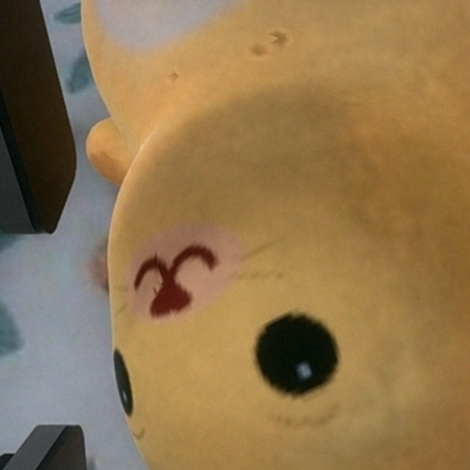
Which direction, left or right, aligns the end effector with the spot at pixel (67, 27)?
left
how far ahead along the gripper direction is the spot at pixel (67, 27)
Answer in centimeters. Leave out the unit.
15.5
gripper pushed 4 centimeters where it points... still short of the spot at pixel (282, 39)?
No
